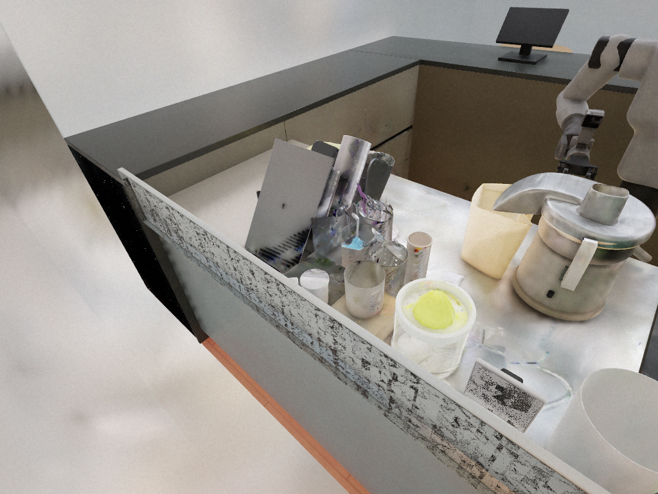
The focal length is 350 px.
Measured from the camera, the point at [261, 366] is 136cm away.
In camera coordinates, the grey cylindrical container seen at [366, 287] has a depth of 85cm.
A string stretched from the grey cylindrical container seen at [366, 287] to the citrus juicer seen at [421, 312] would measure 19cm.
